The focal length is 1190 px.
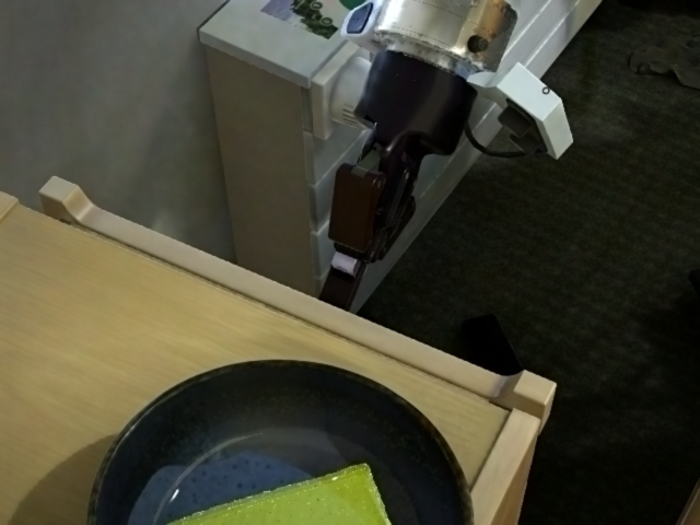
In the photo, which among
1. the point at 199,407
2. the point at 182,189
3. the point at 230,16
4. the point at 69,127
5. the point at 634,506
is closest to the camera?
the point at 199,407

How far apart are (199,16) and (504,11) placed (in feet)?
1.33

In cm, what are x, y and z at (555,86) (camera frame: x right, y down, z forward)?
(33.5, -28.7, 194.0)

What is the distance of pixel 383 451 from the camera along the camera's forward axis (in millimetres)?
648

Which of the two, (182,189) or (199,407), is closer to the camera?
(199,407)

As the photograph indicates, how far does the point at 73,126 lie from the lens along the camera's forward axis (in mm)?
1005

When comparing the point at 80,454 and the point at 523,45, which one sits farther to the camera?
the point at 523,45

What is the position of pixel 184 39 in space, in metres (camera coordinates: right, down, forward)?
(-0.152, -0.205, 1.092)

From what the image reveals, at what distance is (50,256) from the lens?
2.538 ft

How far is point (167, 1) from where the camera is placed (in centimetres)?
104.5

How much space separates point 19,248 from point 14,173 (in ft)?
0.67

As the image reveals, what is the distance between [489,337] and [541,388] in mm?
870

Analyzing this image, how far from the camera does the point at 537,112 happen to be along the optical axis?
2.387 feet

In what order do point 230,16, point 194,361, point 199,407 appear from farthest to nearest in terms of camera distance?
point 230,16
point 194,361
point 199,407

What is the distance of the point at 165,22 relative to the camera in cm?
105.5

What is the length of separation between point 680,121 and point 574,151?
7.34 inches

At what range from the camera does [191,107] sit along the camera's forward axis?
1.15m

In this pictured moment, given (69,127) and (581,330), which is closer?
(69,127)

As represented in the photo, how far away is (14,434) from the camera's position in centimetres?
69.0

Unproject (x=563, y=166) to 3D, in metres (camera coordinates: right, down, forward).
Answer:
(0.329, -0.147, 1.829)

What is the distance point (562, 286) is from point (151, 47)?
0.82 meters

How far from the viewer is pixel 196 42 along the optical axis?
3.646 feet

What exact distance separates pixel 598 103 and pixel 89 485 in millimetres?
1413
